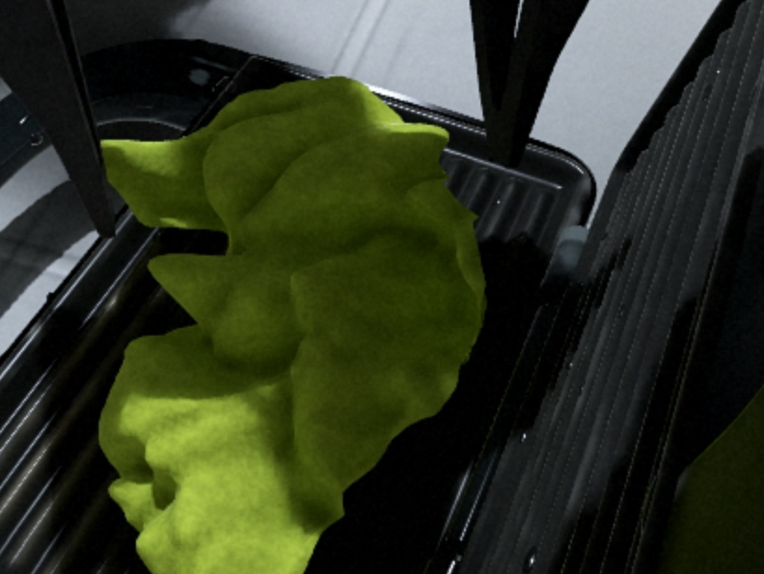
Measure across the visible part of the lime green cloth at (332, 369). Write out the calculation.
Physical span ≈ 8.3 cm
Endpoints: (121, 368), (458, 370)
Span in pixels = √((458 - 121)² + (370 - 368)²) = 337 px
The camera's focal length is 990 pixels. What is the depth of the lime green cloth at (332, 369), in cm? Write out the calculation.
Depth = focal length × physical span / span in pixels = 990 × 8.3 / 337 = 24.4 cm
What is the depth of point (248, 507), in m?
0.23
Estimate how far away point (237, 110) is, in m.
0.31
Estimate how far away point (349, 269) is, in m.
0.26
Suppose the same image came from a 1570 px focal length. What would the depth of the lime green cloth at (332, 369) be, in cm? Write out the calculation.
Depth = focal length × physical span / span in pixels = 1570 × 8.3 / 337 = 38.7 cm
